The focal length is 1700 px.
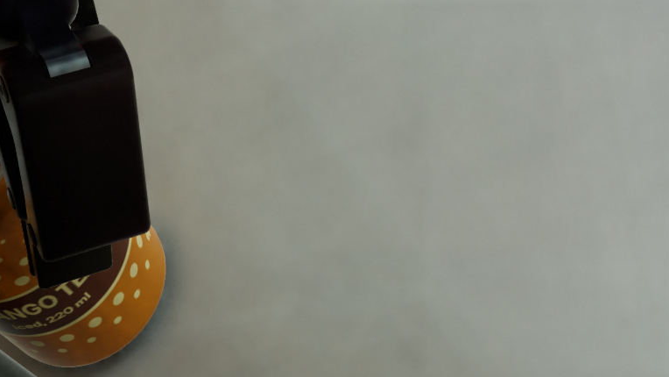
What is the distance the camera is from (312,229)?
538mm

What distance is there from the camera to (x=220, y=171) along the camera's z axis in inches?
22.04

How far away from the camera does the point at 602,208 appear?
0.51 metres

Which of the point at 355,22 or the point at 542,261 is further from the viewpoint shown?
the point at 355,22

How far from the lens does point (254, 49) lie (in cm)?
57.8

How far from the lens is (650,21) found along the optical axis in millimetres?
532

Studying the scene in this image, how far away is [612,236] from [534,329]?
36mm

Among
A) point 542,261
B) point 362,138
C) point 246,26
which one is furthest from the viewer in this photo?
point 246,26

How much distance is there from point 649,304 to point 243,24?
178mm

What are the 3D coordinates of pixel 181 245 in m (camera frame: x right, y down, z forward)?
(-0.049, 0.018, 0.552)

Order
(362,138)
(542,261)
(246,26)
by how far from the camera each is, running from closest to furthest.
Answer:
1. (542,261)
2. (362,138)
3. (246,26)

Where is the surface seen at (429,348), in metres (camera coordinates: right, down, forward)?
(0.028, 0.047, 0.506)

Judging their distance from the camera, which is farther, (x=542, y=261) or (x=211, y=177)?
(x=211, y=177)

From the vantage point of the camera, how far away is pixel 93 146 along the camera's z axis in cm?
38.0

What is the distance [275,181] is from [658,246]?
0.13 metres

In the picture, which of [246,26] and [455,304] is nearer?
[455,304]

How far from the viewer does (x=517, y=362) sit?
0.49m

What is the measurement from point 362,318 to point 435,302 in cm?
2.3

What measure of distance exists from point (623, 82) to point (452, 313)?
0.294 ft

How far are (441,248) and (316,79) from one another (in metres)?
0.08

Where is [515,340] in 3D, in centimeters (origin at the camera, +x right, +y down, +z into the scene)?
(5.3, 4.4, 49.8)

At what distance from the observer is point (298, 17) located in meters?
0.58

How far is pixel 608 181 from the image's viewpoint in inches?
20.16
